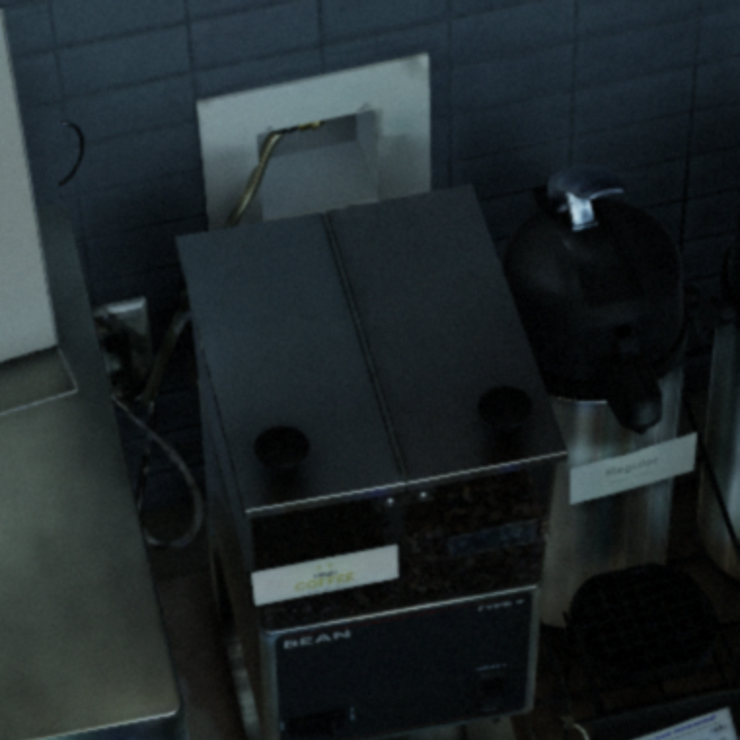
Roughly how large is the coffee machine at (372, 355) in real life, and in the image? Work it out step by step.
True size ≈ 29.4 cm
Endpoints: (346, 208), (417, 605)
Size in the image = √((417 - 346)² + (605 - 208)²) = 403 px
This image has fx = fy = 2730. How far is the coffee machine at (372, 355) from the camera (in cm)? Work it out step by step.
Depth = focal length · true size / size in the image = 2730 · 29.4 / 403 = 199.2 cm
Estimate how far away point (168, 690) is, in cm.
164.5
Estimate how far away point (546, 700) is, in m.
2.18
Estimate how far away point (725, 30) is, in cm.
209.6
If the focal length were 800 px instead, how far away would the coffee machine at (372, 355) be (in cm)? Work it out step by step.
Depth = focal length · true size / size in the image = 800 · 29.4 / 403 = 58.4 cm
